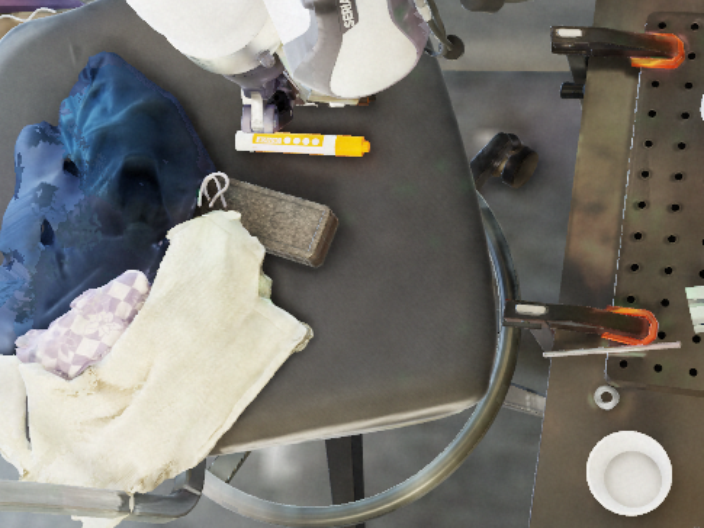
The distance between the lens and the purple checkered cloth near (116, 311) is 1179 mm.
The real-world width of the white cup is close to 59 mm.
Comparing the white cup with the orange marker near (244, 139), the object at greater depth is the orange marker.
